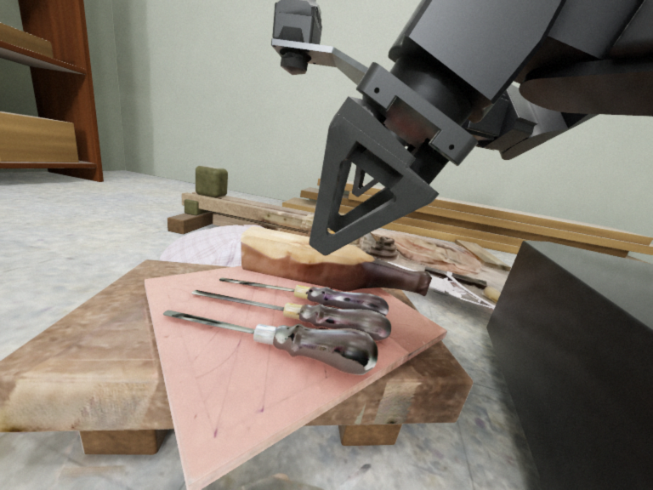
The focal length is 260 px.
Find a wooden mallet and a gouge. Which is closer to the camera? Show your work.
Wooden mallet: pixel (350, 259), depth ≈ 38.6 cm
Gouge: pixel (363, 323), depth ≈ 29.0 cm
Depths: 29.0 < 38.6
Closer: gouge
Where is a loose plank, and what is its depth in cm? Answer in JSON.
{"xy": [492, 261], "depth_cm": 117.1}
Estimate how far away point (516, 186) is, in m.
1.640
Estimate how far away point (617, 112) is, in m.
0.142
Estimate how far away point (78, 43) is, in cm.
129.7
